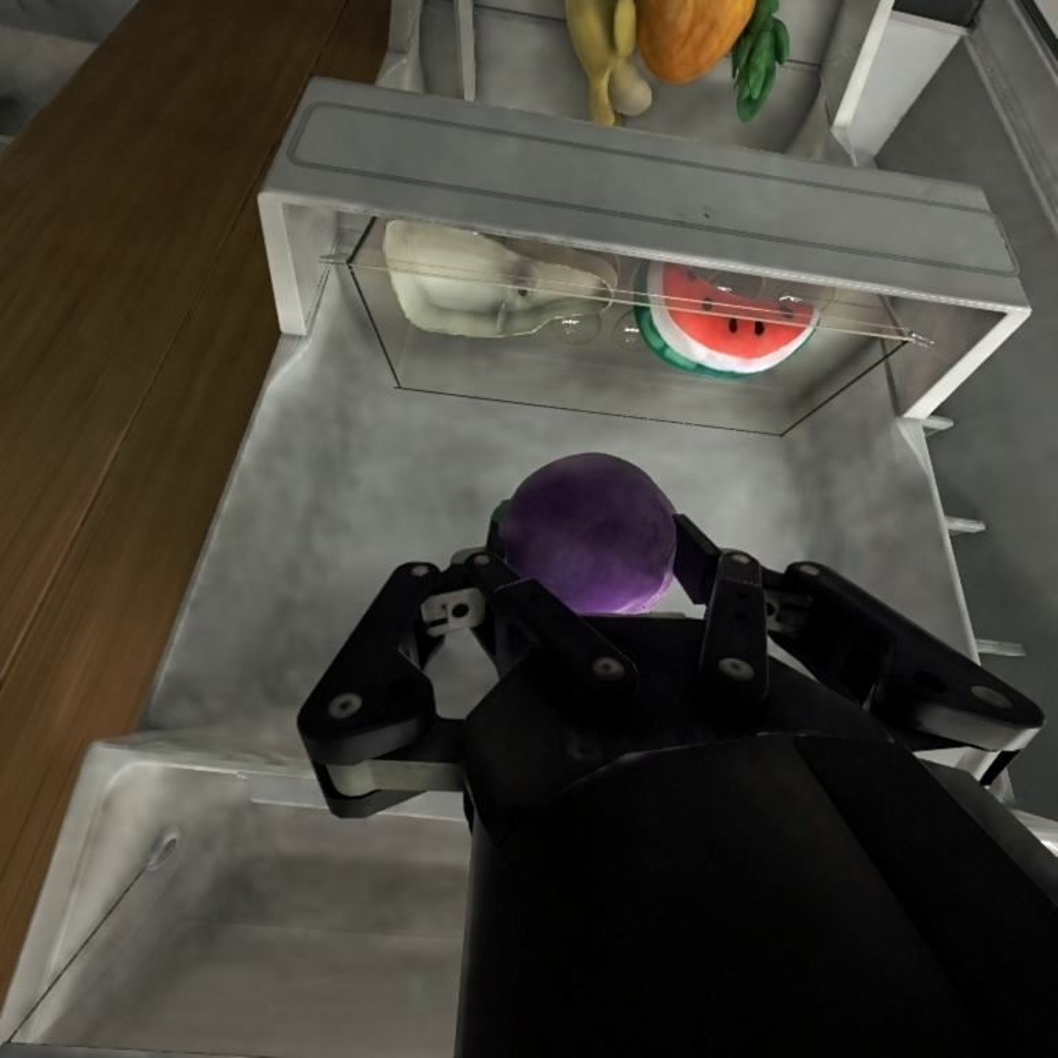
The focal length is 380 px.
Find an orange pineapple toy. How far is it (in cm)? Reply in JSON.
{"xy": [661, 42], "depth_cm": 33.9}
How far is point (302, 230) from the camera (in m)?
0.21
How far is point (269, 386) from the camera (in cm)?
24.0
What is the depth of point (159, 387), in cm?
47.3
